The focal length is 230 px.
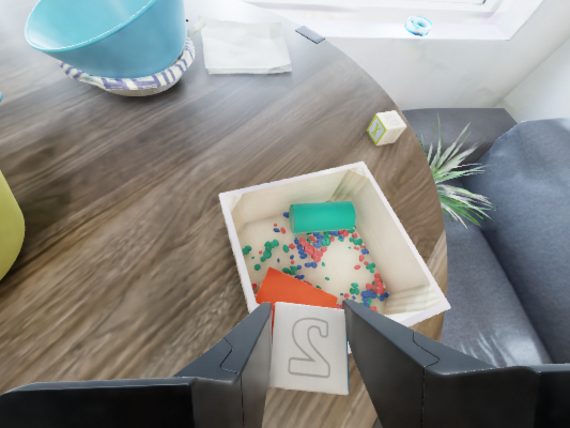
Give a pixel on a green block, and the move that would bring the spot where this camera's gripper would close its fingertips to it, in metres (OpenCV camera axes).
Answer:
(306,216), offset (0.011, -0.041, 0.111)

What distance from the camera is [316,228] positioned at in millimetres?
220

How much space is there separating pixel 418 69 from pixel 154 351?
1284 millimetres

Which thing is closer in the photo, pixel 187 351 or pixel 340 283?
pixel 187 351

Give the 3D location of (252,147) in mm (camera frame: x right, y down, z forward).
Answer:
(-40, -82, 285)

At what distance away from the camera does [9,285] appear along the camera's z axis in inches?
7.39

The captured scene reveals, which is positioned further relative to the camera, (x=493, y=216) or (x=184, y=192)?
(x=493, y=216)

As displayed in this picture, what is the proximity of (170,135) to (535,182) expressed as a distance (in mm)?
1197

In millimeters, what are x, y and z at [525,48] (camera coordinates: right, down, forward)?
(1019, -703, 1018)

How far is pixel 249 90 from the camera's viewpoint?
33.0 cm

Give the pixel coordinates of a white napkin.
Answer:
(235, 56)

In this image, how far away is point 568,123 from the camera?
895 millimetres

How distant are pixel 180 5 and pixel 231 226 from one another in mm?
247

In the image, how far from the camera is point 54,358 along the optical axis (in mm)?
171

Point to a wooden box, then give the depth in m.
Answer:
(397, 270), 0.202 m

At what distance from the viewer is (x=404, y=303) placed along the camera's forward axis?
189mm

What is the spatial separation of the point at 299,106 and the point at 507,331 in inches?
43.50

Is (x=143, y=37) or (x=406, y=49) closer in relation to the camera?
(x=143, y=37)

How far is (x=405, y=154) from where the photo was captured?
313 millimetres

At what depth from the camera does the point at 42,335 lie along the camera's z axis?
0.578 feet

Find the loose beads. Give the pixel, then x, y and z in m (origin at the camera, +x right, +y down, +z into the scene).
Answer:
(327, 242), at (0.042, 0.028, 0.232)
